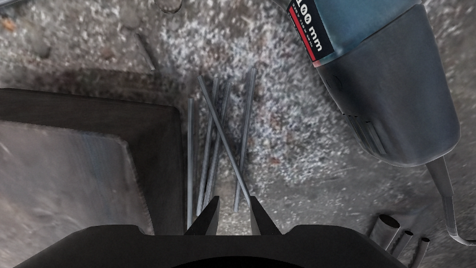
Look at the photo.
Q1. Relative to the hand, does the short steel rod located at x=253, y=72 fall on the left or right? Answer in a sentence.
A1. To line up with the short steel rod located at x=253, y=72, the gripper must shift right.

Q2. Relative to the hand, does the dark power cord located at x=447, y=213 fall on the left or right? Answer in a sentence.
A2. To line up with the dark power cord located at x=447, y=213, the gripper must shift right.

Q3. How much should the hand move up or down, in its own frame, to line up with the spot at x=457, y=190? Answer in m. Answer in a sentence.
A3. The gripper's vertical error to the spot at x=457, y=190, expressed in its own frame, is 0.026 meters down.

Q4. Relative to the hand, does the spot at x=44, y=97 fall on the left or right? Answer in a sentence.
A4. To line up with the spot at x=44, y=97, the gripper must shift left.

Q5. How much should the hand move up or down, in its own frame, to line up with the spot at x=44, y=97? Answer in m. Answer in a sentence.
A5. In the end effector's frame, the vertical correction needed to align with the spot at x=44, y=97 is 0.082 meters up.

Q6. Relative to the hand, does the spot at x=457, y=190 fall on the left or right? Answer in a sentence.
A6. To line up with the spot at x=457, y=190, the gripper must shift right.

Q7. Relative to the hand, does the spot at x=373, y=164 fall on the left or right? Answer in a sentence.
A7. To line up with the spot at x=373, y=164, the gripper must shift right.

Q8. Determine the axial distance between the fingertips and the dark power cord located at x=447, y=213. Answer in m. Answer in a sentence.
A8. Looking down the gripper's axis, the fingertips are behind the dark power cord located at x=447, y=213 by 0.005 meters.

